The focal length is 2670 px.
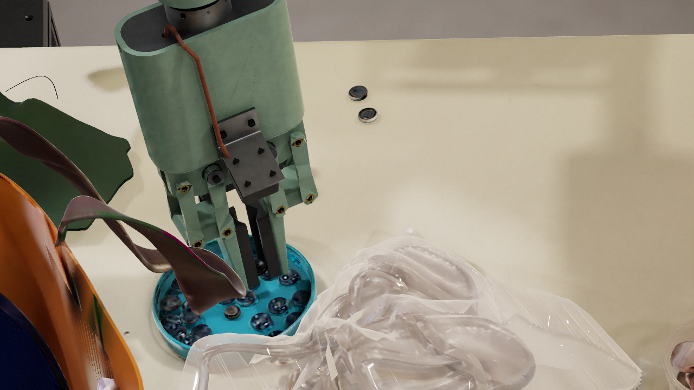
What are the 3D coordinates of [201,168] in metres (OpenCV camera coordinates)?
(-0.086, -0.015, 1.568)

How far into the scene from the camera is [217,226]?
1.60 meters

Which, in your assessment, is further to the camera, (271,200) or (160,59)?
(271,200)

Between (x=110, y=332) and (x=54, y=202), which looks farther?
(x=54, y=202)

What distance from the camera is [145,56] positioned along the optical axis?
4.895 feet

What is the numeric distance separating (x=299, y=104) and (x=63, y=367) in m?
0.29

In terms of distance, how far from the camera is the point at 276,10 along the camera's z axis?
4.957 ft

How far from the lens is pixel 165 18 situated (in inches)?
59.62

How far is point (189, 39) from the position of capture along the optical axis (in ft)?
4.91

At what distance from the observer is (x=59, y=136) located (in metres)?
1.78

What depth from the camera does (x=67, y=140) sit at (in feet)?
5.84

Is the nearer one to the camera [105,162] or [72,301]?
[72,301]

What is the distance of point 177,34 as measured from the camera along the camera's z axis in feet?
4.91

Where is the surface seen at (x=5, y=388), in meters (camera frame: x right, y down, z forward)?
(-0.161, 0.091, 1.260)

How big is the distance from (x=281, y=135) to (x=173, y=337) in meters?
0.15

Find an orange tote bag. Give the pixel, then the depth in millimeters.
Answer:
(79, 336), 1260 millimeters

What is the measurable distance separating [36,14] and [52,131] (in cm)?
92.0

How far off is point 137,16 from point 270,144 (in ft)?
0.39
